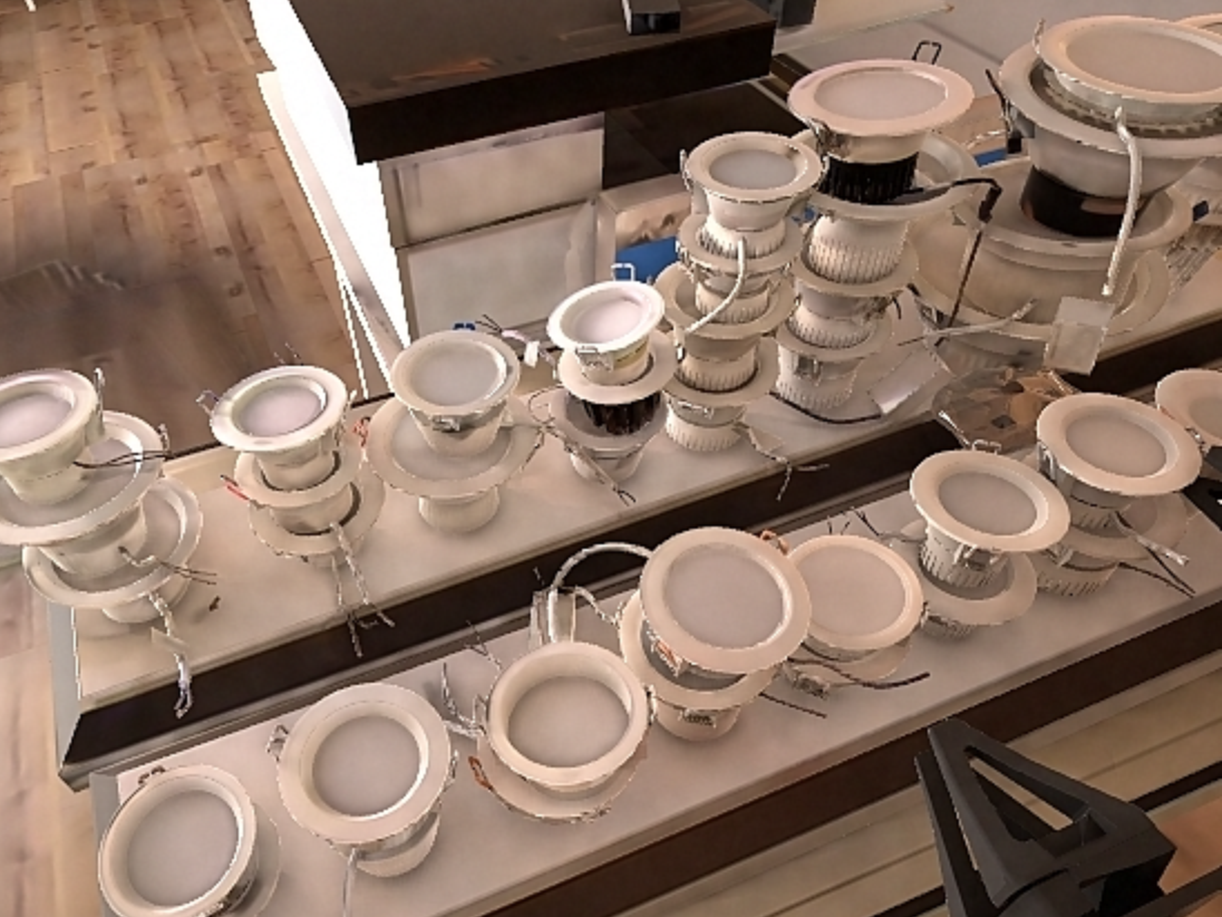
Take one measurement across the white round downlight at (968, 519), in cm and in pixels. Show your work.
Real span ~ 8.5 cm
Edges: (927, 457), (1001, 569)
Span in pixels = sqrt((1001 - 927)**2 + (569 - 457)**2) = 134 px
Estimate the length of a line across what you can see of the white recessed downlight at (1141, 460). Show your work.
Real span ~ 8.0 cm
Edges: (1104, 526), (1168, 416)
Span in pixels = sqrt((1168 - 1104)**2 + (526 - 416)**2) = 127 px
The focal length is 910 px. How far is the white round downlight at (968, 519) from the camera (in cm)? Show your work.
Distance from the camera = focal length * real span / span in pixels = 910 * 8.5 / 134 = 57.7 cm
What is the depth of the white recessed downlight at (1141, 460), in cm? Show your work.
Distance from the camera = focal length * real span / span in pixels = 910 * 8.0 / 127 = 57.3 cm
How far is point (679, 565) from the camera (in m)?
0.523
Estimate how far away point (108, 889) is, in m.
0.487
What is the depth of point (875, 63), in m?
0.647
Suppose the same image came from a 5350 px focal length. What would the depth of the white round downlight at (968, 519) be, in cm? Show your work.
Distance from the camera = focal length * real span / span in pixels = 5350 * 8.5 / 134 = 339.4 cm
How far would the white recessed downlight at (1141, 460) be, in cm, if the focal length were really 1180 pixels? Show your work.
Distance from the camera = focal length * real span / span in pixels = 1180 * 8.0 / 127 = 74.3 cm
